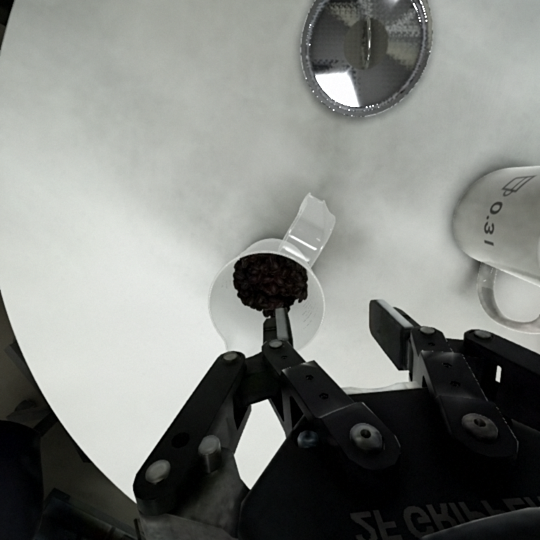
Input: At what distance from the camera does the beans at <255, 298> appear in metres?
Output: 0.257 m.
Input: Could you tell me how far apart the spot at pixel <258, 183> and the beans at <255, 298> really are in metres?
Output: 0.104 m.
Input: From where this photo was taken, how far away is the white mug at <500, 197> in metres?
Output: 0.204 m.
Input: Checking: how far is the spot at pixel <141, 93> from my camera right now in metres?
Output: 0.248 m.
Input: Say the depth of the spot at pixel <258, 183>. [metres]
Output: 0.262 m.
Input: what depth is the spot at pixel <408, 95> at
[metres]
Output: 0.233 m.
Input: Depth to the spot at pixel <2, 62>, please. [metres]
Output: 0.249 m.
